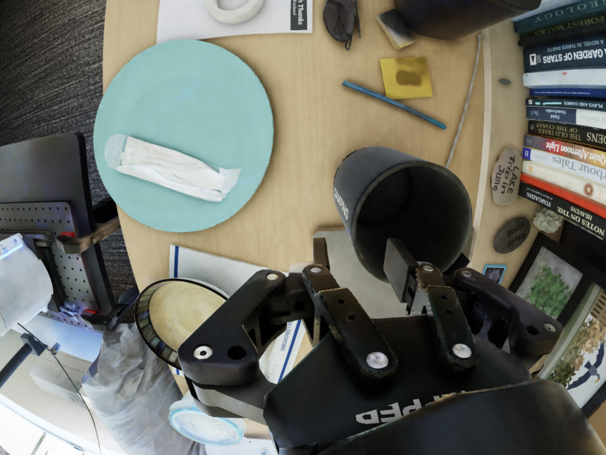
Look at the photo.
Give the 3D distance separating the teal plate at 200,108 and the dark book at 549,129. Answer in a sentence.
It comes to 481 mm.
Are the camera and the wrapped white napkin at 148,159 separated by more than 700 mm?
no
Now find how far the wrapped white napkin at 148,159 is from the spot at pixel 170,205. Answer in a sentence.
They're about 74 mm apart.
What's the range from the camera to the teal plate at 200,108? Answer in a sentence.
I'd estimate 331 mm.
